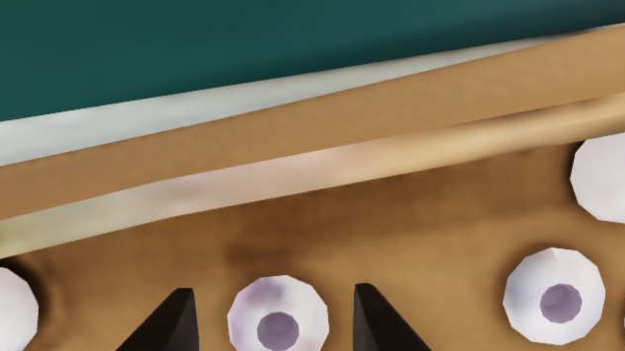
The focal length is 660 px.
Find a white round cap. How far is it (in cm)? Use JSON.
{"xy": [294, 310], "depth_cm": 12.0}
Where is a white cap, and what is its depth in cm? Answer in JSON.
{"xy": [614, 172], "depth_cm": 11.7}
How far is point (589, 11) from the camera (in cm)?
13.2
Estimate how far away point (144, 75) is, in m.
0.132
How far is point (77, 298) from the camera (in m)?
0.128
